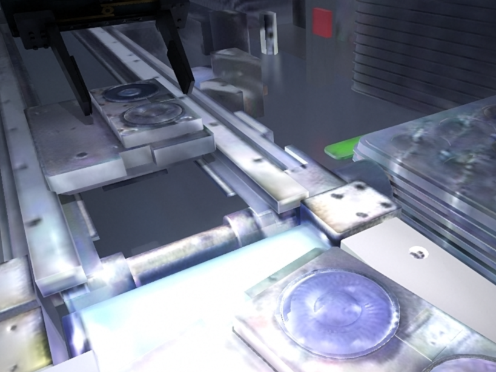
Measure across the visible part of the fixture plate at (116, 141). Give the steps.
Real size ≈ 12.0 cm
Opposite edges: (37, 154), (194, 110)
Size in pixels = √((194 − 37)² + (154 − 110)²) = 163 px
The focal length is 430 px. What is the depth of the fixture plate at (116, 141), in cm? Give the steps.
Distance from the camera = focal length × real size / size in pixels = 430 × 12.0 / 163 = 31.7 cm
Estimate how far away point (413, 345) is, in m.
0.16
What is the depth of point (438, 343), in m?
0.16
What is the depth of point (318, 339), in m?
0.16
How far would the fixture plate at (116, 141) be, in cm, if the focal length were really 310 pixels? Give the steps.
Distance from the camera = focal length × real size / size in pixels = 310 × 12.0 / 163 = 22.8 cm
